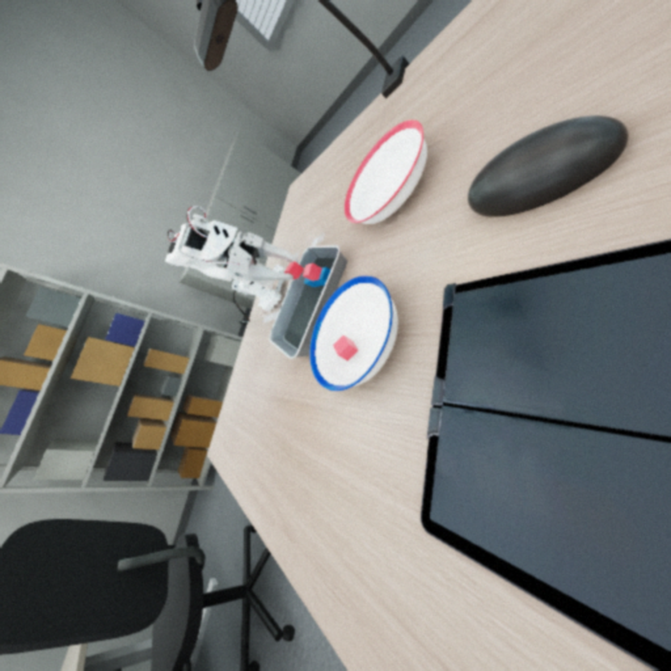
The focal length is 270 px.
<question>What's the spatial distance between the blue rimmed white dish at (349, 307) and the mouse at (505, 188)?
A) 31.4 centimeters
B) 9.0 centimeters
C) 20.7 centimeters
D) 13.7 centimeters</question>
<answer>C</answer>
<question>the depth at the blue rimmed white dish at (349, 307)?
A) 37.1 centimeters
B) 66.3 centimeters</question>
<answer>A</answer>
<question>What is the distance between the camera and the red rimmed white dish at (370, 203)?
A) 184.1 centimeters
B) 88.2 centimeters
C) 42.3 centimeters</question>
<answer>C</answer>
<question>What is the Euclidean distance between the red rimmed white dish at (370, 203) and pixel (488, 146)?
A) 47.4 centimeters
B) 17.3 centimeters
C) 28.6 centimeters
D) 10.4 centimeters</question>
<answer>B</answer>
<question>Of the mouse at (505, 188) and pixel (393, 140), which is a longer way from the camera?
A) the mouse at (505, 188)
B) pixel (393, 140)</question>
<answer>B</answer>
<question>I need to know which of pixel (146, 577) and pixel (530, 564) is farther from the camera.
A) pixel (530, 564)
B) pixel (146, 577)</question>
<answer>B</answer>
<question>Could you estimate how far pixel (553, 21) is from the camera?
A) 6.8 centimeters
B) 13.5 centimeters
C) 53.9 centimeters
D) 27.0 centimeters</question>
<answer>D</answer>
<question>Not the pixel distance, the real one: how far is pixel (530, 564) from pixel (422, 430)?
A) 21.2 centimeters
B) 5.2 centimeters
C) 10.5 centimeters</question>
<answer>C</answer>
